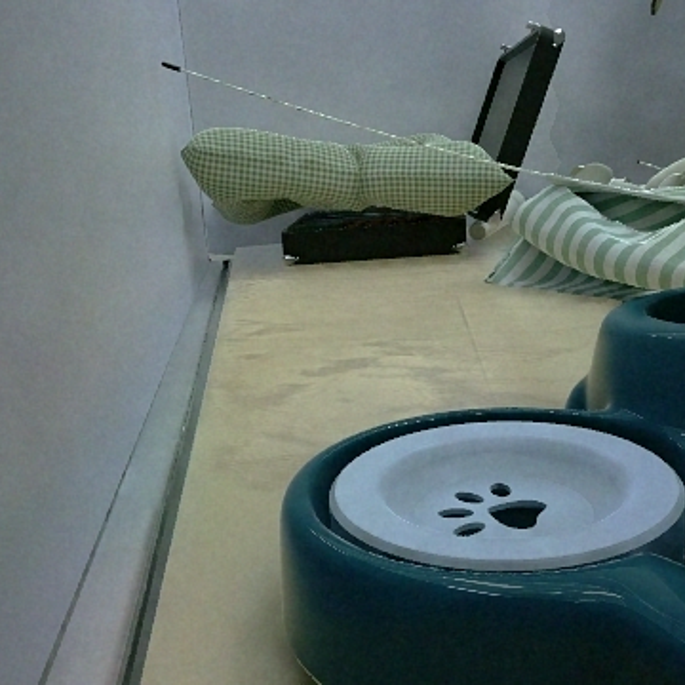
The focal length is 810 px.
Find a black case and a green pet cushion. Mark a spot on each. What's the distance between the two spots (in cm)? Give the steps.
Black case: pixel (518, 111), depth ~ 84.6 cm
Green pet cushion: pixel (242, 195), depth ~ 82.5 cm
Offset across the image ~ 29.9 cm
Depth offset = 84.6 - 82.5 = 2.1 cm
Distance = sqrt(offset across the image**2 + depth offset**2) = sqrt(29.9**2 + 2.1**2) = 30.0 cm
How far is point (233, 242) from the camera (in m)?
1.164
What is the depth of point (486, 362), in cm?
44.4
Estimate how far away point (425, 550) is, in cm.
17.3
